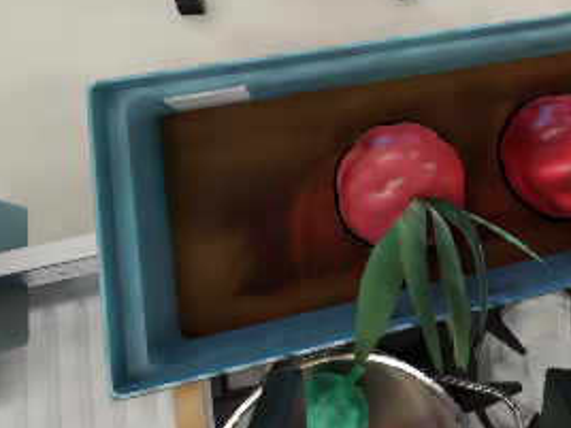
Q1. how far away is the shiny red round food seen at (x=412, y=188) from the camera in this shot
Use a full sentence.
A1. The shiny red round food seen at (x=412, y=188) is at a depth of 129 mm.

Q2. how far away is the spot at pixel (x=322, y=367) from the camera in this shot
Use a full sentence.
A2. The spot at pixel (x=322, y=367) is at a depth of 260 mm.

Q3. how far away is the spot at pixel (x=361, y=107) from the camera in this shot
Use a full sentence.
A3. The spot at pixel (x=361, y=107) is at a depth of 157 mm.

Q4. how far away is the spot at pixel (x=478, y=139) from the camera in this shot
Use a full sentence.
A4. The spot at pixel (x=478, y=139) is at a depth of 147 mm.

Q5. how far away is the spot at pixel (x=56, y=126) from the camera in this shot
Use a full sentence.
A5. The spot at pixel (x=56, y=126) is at a depth of 999 mm.

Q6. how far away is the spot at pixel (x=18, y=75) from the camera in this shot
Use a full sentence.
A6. The spot at pixel (x=18, y=75) is at a depth of 1026 mm.

